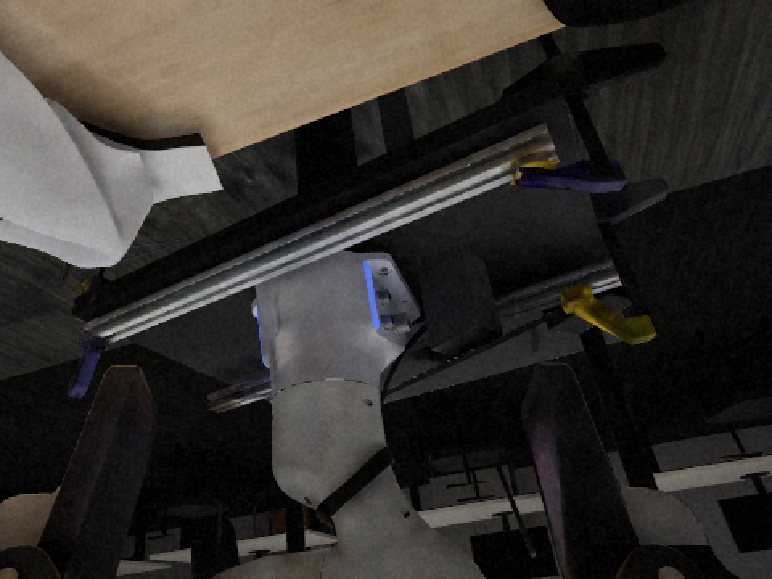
(1) How much approach distance remains between the fingertips and the spot at (20,76), in cm? A rough figure will do. Reply in plain English.
Solution: Around 28 centimeters forward.
(2) Need depth of the spot at (84,153) from the camera. Give it in cm. A rough figure will do. Reply in plain English.
Solution: It's roughly 41 centimeters from the lens.
(3) how far ahead of the gripper tips is the spot at (73,26) along its axis
Give it in cm. A rough figure will do. Reply in plain English.
Solution: About 31 centimeters, forward only.
(4) Would the gripper have to move left or right to meet the spot at (20,76)? Reply in plain English.
Solution: Pretty sure it's left.
(5) I need to center on the spot at (73,26). Shift left or right? Reply in plain English.
Solution: For the spot at (73,26), it's left.
(6) Please say if the spot at (84,153) is on the left or right of the tool. Reply in plain English.
Solution: Left!
